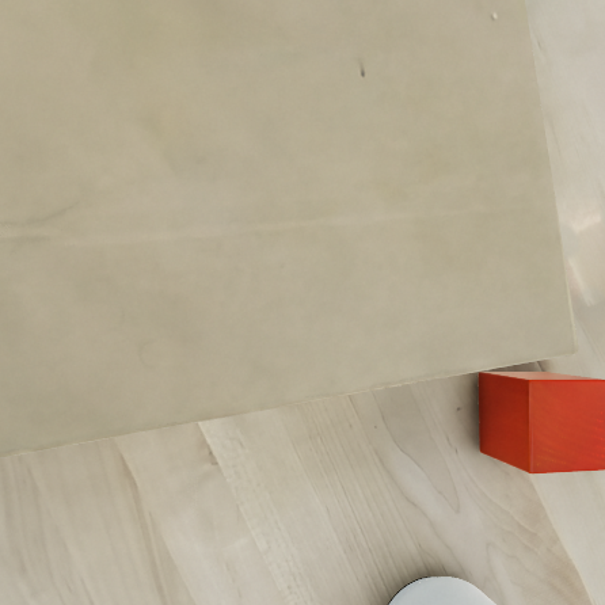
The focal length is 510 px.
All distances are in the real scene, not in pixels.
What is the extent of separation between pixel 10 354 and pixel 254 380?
9.0 cm

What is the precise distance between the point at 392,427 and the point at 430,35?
0.717ft

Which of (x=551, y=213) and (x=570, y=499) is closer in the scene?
(x=551, y=213)

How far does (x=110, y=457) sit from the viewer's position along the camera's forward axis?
0.921ft

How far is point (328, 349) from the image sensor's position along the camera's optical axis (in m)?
0.22

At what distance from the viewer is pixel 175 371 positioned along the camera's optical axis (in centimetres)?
20.2

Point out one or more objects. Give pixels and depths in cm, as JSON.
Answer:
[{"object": "red block", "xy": [552, 422], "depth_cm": 28.2}, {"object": "brown cardboard box", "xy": [109, 111], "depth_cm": 19.9}]

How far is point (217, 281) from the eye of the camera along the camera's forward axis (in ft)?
0.68

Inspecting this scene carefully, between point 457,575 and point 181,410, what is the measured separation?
0.731 ft

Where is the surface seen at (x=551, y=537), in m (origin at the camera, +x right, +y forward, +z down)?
(0.161, 0.335, 0.151)

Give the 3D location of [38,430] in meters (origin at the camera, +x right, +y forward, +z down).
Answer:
(-0.096, 0.191, 0.046)

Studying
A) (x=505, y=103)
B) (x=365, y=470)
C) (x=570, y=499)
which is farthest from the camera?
(x=570, y=499)

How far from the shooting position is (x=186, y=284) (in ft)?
0.67

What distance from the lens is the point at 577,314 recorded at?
350 millimetres

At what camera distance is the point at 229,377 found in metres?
0.21

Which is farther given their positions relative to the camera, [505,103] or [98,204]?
[505,103]

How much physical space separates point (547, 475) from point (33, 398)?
30.7 cm

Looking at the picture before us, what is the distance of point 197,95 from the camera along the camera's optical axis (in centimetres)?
20.7
